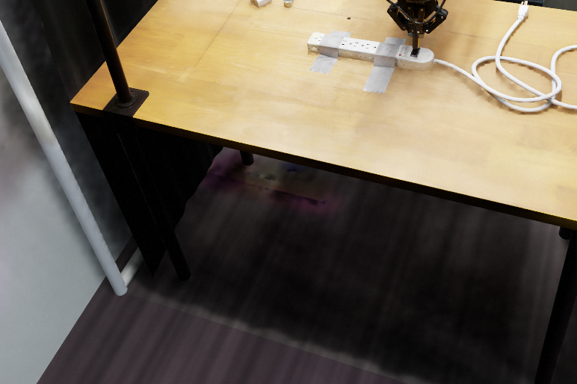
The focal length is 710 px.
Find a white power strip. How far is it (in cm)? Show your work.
Location: (402, 61)
Endpoints: (396, 55), (434, 61)
Apparent size = √((434 - 396)² + (61 - 55)²) = 38 px
Actual size ≈ 8.5 cm
Distance from the camera = focal length · actual size / apparent size = 710 · 8.5 / 38 = 158.8 cm
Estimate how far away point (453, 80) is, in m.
1.531
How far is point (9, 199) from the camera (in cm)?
172.0
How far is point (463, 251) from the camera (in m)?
2.089
